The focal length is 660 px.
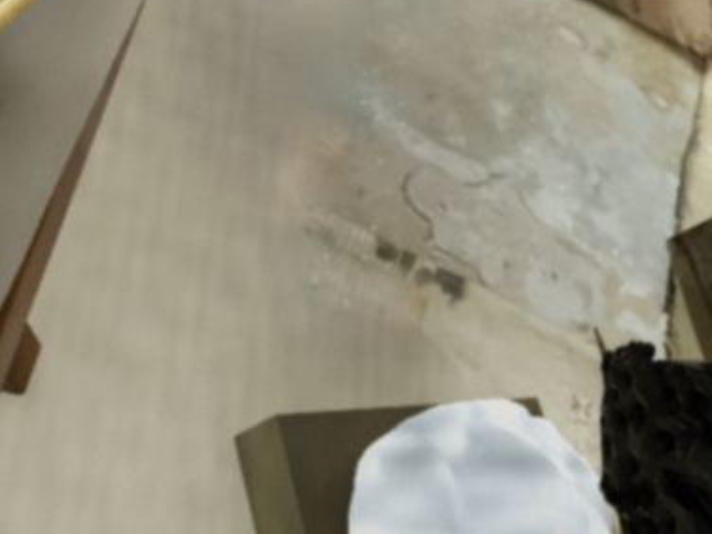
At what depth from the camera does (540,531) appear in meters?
0.30

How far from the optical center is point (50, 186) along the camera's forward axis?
146 millimetres

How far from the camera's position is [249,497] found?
41.1cm

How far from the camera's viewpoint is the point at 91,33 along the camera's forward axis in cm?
15.9

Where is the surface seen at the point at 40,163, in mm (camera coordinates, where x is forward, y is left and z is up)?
(146, 73, 24)

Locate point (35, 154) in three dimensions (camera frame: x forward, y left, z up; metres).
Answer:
(0.145, 0.074, 0.026)

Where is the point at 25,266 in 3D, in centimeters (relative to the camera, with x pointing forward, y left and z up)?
(17.5, 9.3, 0.0)

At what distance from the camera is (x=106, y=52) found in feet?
0.53

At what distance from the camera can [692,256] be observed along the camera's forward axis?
0.66 meters

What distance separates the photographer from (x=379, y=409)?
385 millimetres

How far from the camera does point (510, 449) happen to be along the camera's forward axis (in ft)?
1.07

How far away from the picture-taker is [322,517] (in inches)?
13.61
